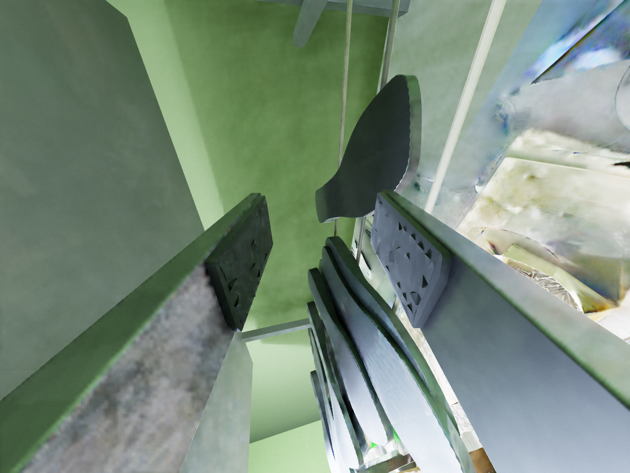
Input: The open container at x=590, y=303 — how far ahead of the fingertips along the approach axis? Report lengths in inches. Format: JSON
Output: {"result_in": 1.9}
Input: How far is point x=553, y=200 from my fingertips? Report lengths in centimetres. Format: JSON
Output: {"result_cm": 31.4}
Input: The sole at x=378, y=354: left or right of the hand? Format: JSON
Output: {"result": "right"}
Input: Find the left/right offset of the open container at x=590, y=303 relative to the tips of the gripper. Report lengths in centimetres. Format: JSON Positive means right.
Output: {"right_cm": 26.8}
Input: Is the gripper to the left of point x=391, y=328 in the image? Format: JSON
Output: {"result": true}
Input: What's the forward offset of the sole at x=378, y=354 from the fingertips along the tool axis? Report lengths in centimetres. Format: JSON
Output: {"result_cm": 2.3}
